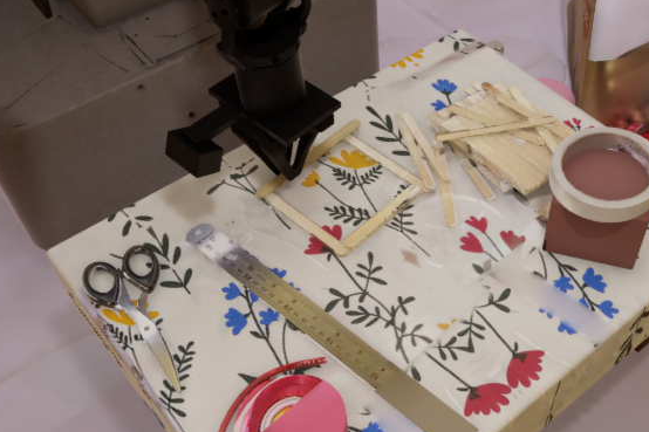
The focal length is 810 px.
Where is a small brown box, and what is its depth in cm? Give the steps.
Pixel: (624, 235)
Edges: (547, 220), (643, 239)
Size in the image = √((643 − 547)² + (239 − 220)²) = 98 px
Real size ≈ 8.2 cm
Depth = focal length × real size / size in the image = 810 × 8.2 / 98 = 67.8 cm
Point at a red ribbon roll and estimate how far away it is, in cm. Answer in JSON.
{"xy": [288, 408], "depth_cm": 60.2}
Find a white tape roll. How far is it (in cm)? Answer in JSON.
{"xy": [639, 144], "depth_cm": 71.0}
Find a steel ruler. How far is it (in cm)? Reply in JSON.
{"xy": [408, 392], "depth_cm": 64.9}
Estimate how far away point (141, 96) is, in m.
0.862
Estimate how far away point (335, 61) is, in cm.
102.0
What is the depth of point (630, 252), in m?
0.711
